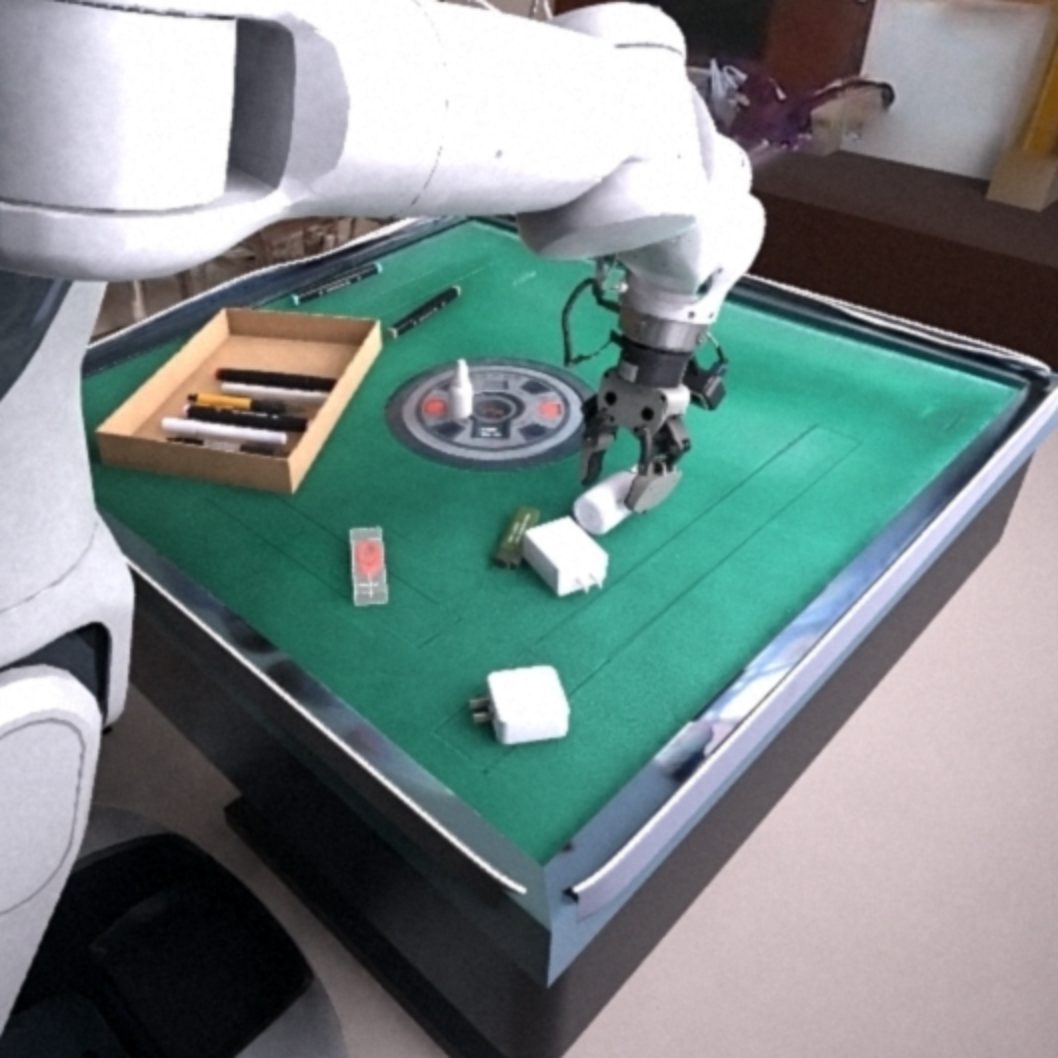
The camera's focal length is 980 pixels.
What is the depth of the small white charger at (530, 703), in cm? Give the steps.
Physical size ≈ 5.5 cm
Edge pixels: (490, 709), (565, 699)
Size in pixels = √((565 − 490)² + (709 − 699)²) = 76 px
Depth = focal length × physical size ÷ size in pixels = 980 × 5.5 ÷ 76 = 70.9 cm
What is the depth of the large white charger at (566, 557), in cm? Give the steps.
Physical size ≈ 6.8 cm
Edge pixels: (538, 526), (591, 585)
Size in pixels = √((591 − 538)² + (585 − 526)²) = 79 px
Depth = focal length × physical size ÷ size in pixels = 980 × 6.8 ÷ 79 = 84.4 cm
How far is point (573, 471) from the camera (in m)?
0.986
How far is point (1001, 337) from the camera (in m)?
2.381
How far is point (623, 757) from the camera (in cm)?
69.5
